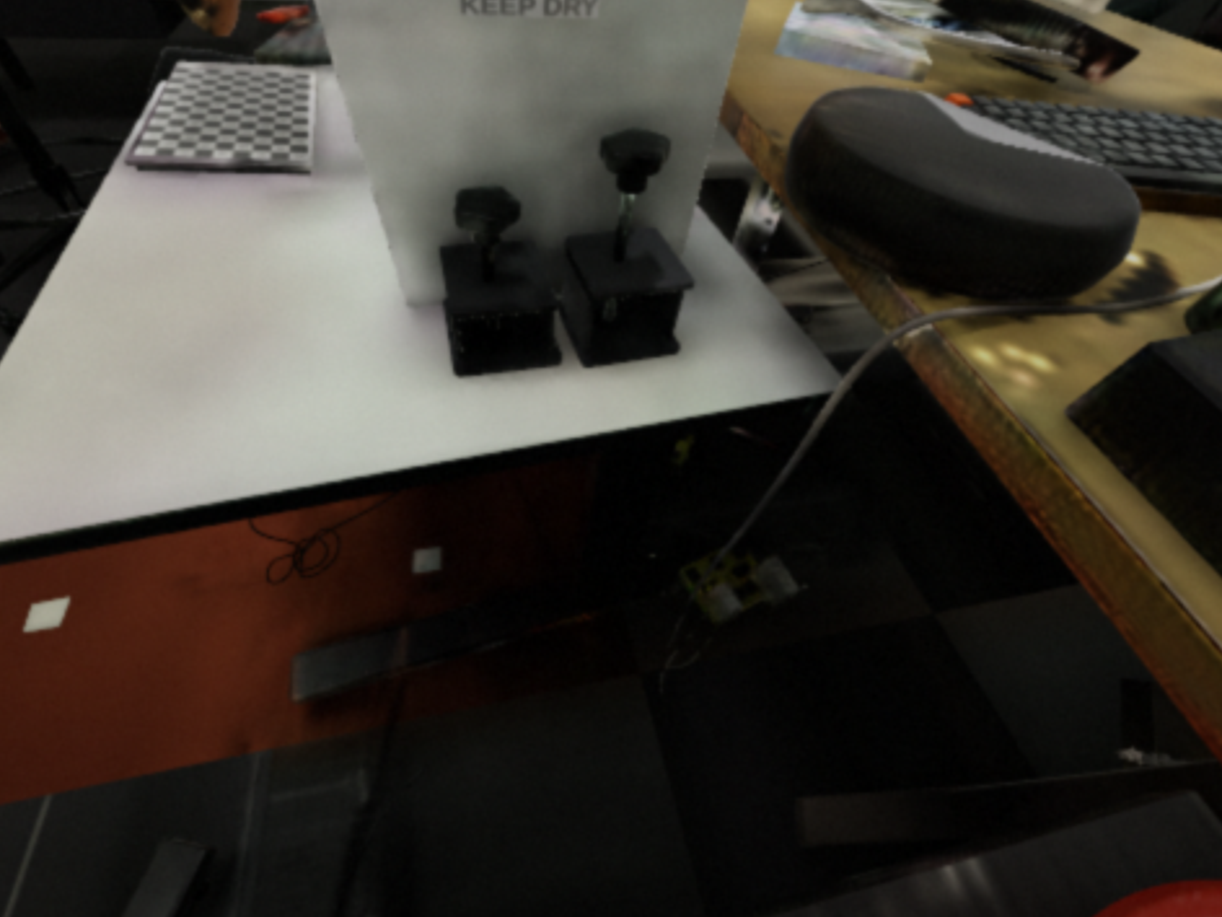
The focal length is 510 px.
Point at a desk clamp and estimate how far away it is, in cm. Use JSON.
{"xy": [625, 312], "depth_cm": 45.5}
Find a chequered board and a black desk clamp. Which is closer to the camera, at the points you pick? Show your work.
Chequered board: pixel (247, 123), depth ≈ 63.4 cm
Black desk clamp: pixel (477, 304), depth ≈ 36.1 cm
Comparison: 36.1 < 63.4
Closer: black desk clamp
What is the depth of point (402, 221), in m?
0.384
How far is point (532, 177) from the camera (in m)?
0.378
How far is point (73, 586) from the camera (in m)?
0.909
